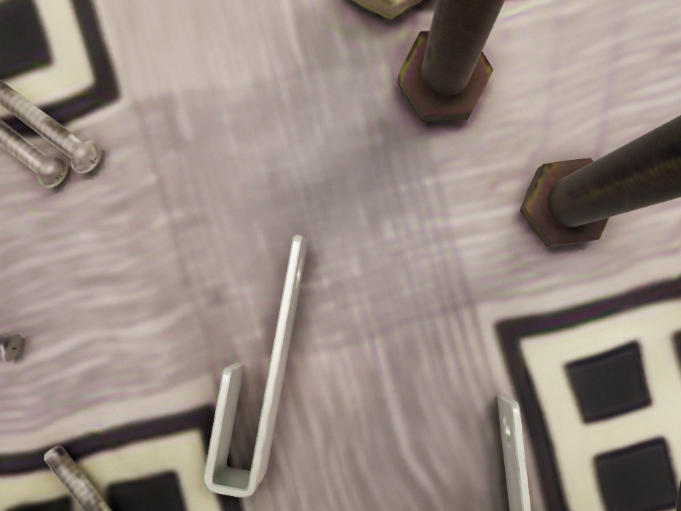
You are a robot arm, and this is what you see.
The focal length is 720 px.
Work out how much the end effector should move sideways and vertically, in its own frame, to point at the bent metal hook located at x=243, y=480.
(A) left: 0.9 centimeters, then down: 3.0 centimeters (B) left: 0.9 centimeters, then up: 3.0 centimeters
A
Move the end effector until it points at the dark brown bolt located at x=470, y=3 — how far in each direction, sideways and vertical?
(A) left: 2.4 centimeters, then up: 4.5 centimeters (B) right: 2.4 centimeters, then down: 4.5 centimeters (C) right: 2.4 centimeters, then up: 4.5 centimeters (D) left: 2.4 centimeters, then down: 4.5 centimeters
C
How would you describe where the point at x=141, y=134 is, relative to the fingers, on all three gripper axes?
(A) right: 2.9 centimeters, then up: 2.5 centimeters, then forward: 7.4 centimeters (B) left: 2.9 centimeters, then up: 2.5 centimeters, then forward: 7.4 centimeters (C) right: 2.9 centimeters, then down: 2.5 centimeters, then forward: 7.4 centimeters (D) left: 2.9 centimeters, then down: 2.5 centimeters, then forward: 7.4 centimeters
B
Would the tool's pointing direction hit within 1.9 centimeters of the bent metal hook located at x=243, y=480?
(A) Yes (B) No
B
